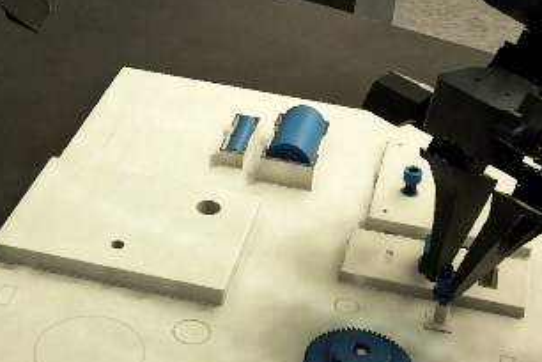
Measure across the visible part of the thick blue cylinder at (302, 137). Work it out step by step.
Real size ≈ 3.3 cm
Opposite edges: (278, 126), (320, 145)
Apparent size = √((320 − 278)² + (145 − 126)²) = 46 px
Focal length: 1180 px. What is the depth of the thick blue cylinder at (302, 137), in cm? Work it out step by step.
Distance from the camera = focal length × real size / apparent size = 1180 × 3.3 / 46 = 84.7 cm
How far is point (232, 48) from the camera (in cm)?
102.3
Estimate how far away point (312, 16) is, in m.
1.087
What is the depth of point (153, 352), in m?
0.684
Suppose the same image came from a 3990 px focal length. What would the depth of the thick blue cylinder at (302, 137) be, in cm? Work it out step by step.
Distance from the camera = focal length × real size / apparent size = 3990 × 3.3 / 46 = 286.2 cm
